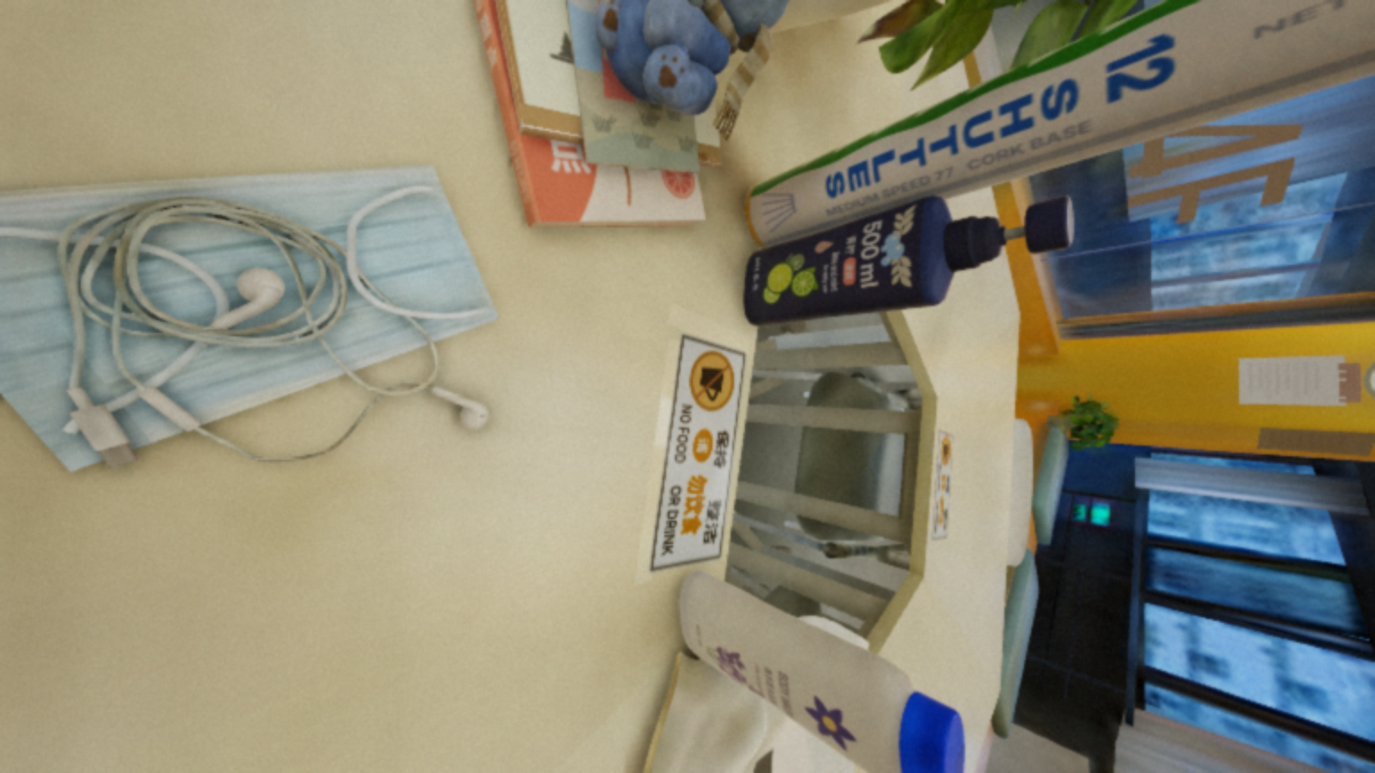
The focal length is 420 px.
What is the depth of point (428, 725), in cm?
24.2
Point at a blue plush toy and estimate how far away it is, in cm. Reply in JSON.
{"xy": [675, 33], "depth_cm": 23.7}
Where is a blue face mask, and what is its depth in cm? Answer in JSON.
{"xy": [437, 294], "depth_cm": 24.2}
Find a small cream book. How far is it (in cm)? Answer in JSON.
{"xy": [541, 63], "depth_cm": 26.1}
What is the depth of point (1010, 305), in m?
1.151
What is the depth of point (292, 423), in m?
0.203
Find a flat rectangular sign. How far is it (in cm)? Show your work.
Pixel: (683, 518)
Opposite edges: (678, 566), (710, 320)
Size in the image = √((710 − 678)² + (566 − 320)²) = 248 px
Actual size ≈ 22.0 cm
Distance = focal length × actual size / size in the image = 420 × 22.0 / 248 = 37.3 cm
